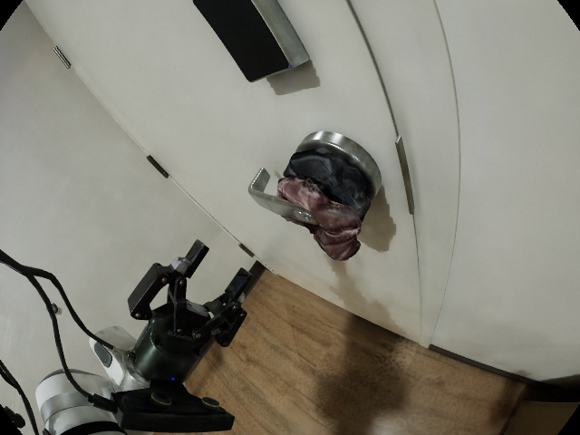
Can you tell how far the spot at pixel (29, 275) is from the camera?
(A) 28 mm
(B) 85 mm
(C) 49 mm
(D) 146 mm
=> (B)
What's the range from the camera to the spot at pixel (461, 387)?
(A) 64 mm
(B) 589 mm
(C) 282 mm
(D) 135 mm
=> (B)
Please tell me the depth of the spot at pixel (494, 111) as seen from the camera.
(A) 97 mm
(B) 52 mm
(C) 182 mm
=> (A)
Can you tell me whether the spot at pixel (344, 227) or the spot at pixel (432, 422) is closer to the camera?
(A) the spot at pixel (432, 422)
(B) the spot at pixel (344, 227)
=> (B)
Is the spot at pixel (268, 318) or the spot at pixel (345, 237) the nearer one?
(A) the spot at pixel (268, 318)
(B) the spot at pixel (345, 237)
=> (B)
